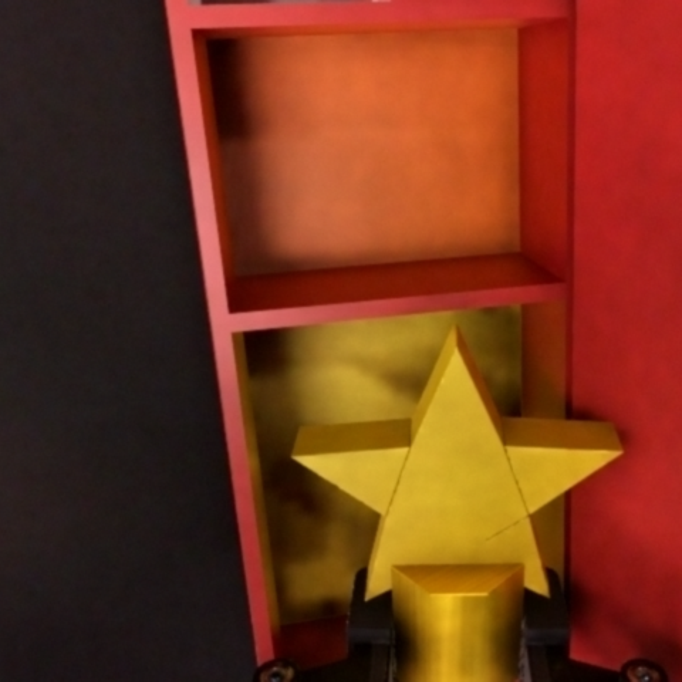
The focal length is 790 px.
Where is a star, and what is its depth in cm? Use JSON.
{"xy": [452, 473], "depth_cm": 12.7}
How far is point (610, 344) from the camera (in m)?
0.129
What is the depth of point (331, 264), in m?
0.153
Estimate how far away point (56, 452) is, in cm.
15.7
